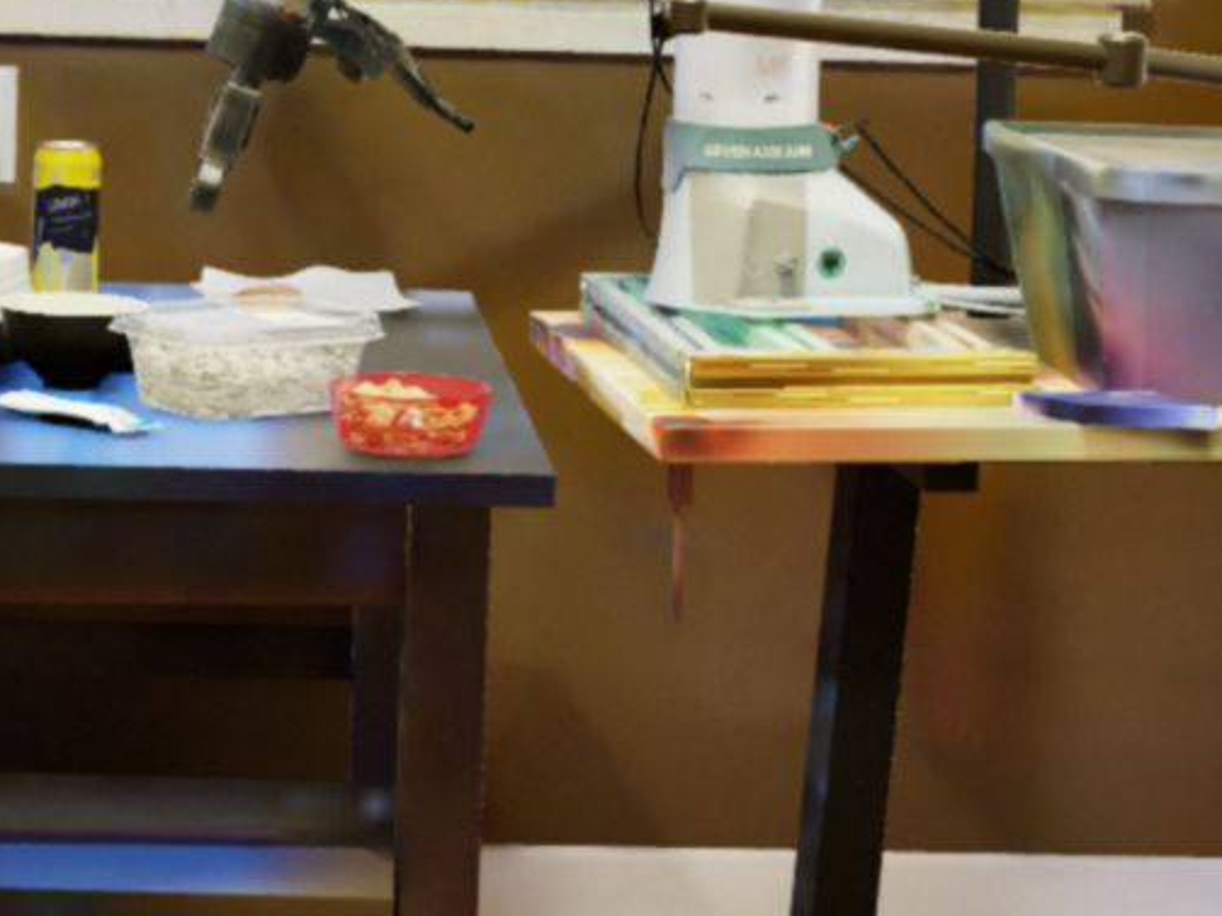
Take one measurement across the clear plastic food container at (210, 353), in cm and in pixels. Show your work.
True size ≈ 17.1 cm
Edges: (134, 364), (361, 349)
Apparent size = √((361 - 134)² + (364 - 349)²) = 227 px
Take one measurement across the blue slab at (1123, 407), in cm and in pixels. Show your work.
True size ≈ 15.4 cm
Edges: (1013, 404), (1218, 411)
Apparent size = √((1218 - 1013)² + (411 - 404)²) = 205 px
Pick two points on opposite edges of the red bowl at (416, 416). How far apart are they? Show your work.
True size ≈ 11.0 cm
Edges: (333, 415), (485, 415)
Apparent size = 485 - 333 = 152 px
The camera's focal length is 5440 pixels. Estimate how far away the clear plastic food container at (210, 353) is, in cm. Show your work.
Depth = focal length × true size / apparent size = 5440 × 17.1 / 227 = 409.8 cm
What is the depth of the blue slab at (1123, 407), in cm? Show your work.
Depth = focal length × true size / apparent size = 5440 × 15.4 / 205 = 408.7 cm
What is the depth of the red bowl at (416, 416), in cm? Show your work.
Depth = focal length × true size / apparent size = 5440 × 11.0 / 152 = 393.7 cm
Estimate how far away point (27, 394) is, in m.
4.028
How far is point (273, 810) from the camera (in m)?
4.063
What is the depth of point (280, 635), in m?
4.969
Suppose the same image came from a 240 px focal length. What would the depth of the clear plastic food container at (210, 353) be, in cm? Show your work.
Depth = focal length × true size / apparent size = 240 × 17.1 / 227 = 18.1 cm
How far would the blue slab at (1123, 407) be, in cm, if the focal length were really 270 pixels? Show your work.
Depth = focal length × true size / apparent size = 270 × 15.4 / 205 = 20.3 cm
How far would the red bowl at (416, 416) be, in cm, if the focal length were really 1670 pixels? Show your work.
Depth = focal length × true size / apparent size = 1670 × 11.0 / 152 = 120.9 cm
